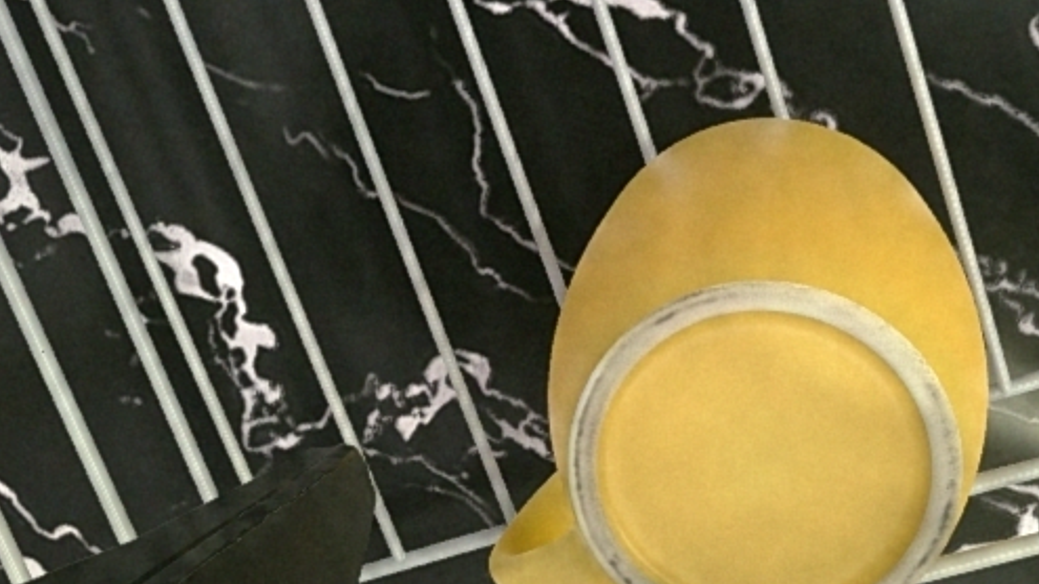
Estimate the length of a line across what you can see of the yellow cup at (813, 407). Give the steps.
Physical span ≈ 6.6 cm
Endpoints: (556, 333), (979, 456)
Apparent span = √((979 - 556)² + (456 - 333)²) = 441 px
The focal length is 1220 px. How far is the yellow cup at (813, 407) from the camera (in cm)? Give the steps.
Depth = focal length × physical span / apparent span = 1220 × 6.6 / 441 = 18.3 cm
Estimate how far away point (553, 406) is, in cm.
19.3
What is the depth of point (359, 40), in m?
0.29
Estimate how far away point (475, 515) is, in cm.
32.1
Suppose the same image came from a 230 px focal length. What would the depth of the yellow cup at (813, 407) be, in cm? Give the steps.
Depth = focal length × physical span / apparent span = 230 × 6.6 / 441 = 3.4 cm
